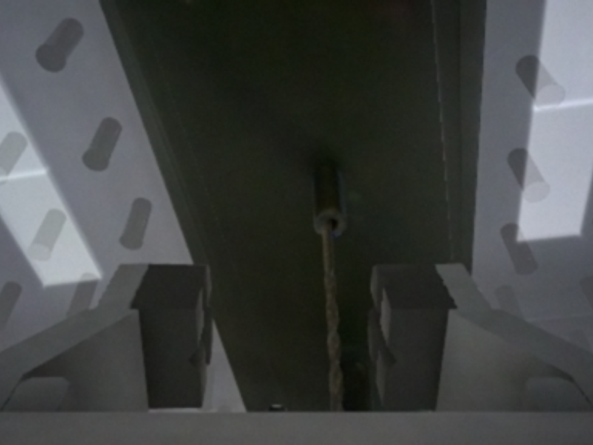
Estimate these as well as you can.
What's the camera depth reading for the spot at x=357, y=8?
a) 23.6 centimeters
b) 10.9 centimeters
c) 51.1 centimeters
b) 10.9 centimeters
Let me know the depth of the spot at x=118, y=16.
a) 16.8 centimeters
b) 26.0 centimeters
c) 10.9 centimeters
c) 10.9 centimeters
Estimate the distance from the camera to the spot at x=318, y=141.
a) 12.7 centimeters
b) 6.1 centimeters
a) 12.7 centimeters
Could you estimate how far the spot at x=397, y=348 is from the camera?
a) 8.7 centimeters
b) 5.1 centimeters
a) 8.7 centimeters
